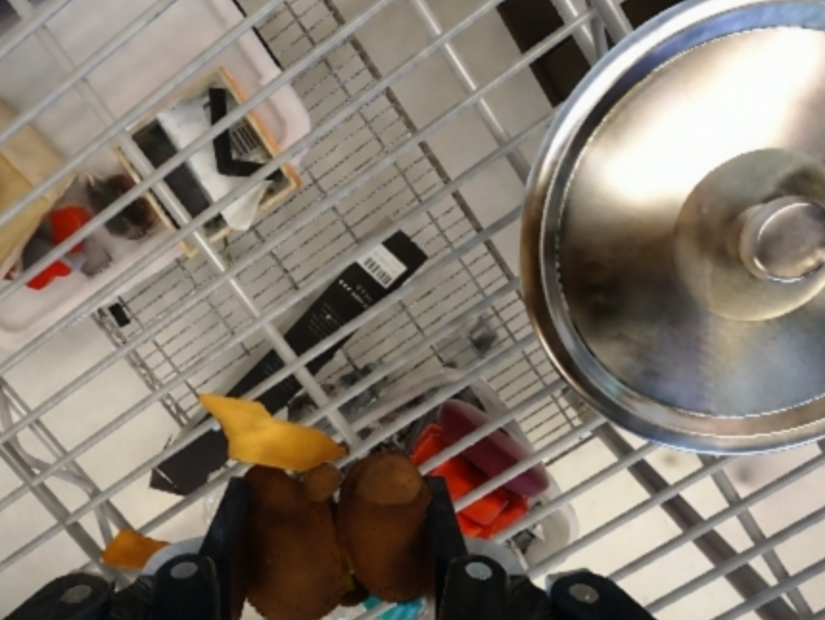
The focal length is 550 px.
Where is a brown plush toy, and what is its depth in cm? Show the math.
Pixel: (390, 524)
Endpoints: (251, 511), (418, 471)
Size in the image = sqrt((418 - 251)^2 + (511 - 471)^2) = 172 px
Real size ≈ 4.4 cm
Distance = focal length * real size / size in the image = 550 * 4.4 / 172 = 14.1 cm
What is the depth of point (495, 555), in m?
0.123
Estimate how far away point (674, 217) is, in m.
0.114
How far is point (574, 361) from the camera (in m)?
0.121
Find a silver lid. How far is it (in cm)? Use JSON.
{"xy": [664, 244], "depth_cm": 11.5}
